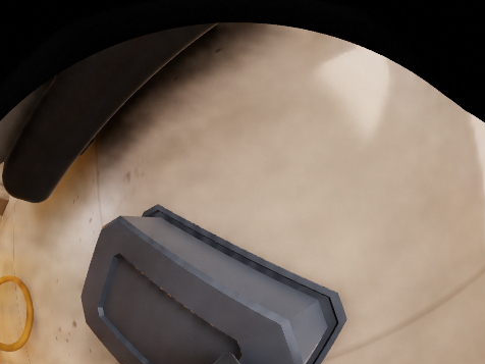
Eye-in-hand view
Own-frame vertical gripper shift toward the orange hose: down
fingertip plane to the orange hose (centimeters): 17.7
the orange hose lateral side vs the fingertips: left
